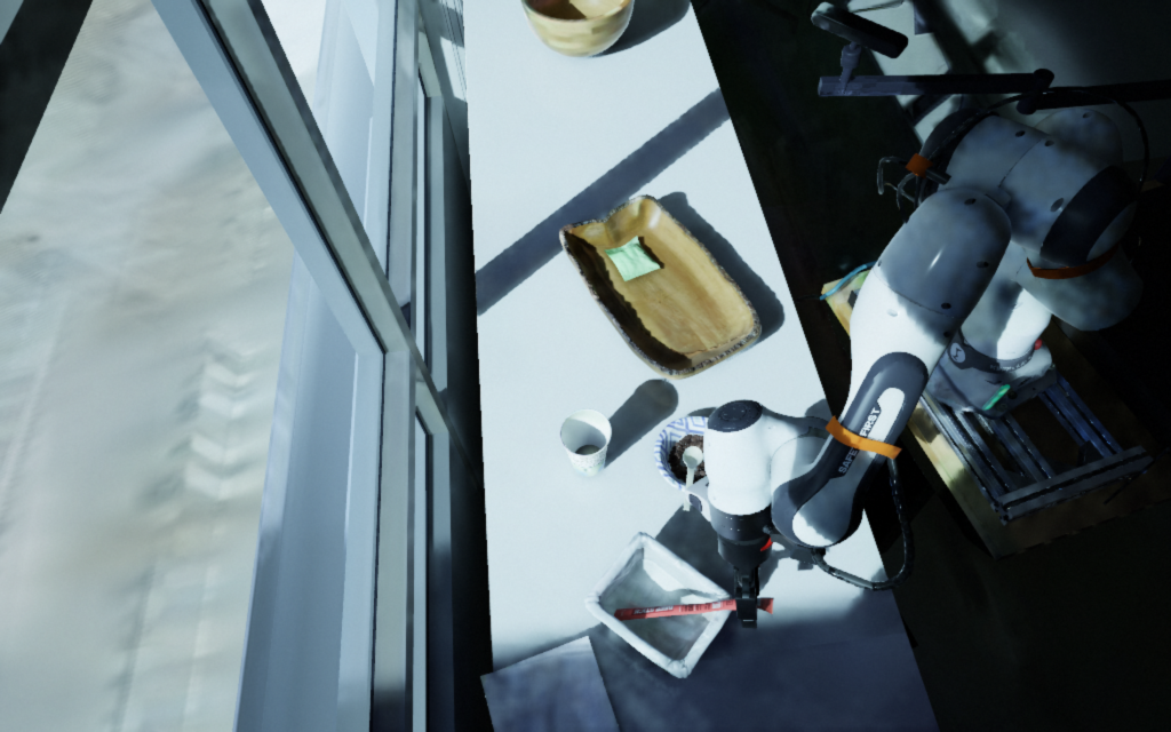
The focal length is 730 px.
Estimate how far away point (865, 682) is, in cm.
111.4
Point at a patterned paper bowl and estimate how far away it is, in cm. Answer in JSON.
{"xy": [664, 445], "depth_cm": 131.6}
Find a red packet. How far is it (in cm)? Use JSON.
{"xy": [718, 605], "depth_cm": 109.0}
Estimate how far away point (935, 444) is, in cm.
131.1
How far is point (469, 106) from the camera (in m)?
1.887
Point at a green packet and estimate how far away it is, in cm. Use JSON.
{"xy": [639, 263], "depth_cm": 153.1}
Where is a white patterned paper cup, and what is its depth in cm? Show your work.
Position in the image: (590, 452)
Edges: (559, 434), (607, 447)
Apparent span = √((607 - 559)² + (447 - 434)²) = 50 px
Physical span ≈ 8.4 cm
Depth = focal length · physical span / apparent span = 730 · 8.4 / 50 = 122.6 cm
